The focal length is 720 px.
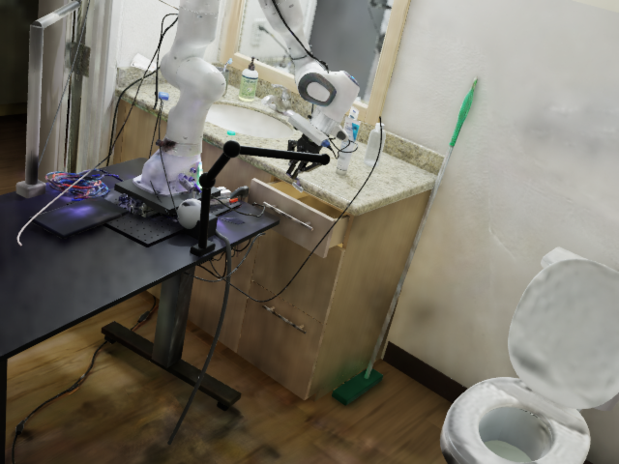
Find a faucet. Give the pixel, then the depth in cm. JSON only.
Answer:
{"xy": [283, 105], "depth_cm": 291.4}

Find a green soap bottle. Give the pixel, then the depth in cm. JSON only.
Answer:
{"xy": [246, 88], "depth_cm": 296.5}

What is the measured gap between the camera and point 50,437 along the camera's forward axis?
2253 mm

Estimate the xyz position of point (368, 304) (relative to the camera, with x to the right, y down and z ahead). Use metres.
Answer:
(0.222, 0.269, 2.675)

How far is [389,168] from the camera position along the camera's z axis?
260.3 cm

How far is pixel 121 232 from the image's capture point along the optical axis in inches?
78.00

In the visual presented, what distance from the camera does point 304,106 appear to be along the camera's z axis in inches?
116.06

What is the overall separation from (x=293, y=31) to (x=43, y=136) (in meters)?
1.817

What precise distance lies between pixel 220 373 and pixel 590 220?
4.699 ft

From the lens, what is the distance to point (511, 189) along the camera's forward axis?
2.489m

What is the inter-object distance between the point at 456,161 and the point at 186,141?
101.4 cm

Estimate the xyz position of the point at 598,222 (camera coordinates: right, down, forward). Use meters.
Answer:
(0.940, -0.030, 2.328)

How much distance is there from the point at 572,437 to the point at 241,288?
4.043 ft

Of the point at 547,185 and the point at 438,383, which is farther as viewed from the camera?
the point at 438,383

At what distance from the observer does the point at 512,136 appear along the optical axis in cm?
244.4

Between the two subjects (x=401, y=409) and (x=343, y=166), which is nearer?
(x=343, y=166)

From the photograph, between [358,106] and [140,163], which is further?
[358,106]

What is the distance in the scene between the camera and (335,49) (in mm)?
2808

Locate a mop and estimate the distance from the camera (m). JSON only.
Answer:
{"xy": [342, 395], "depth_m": 2.694}

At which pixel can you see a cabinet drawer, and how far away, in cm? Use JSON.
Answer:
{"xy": [277, 332], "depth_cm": 259.5}

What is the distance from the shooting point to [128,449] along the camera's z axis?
89.49 inches
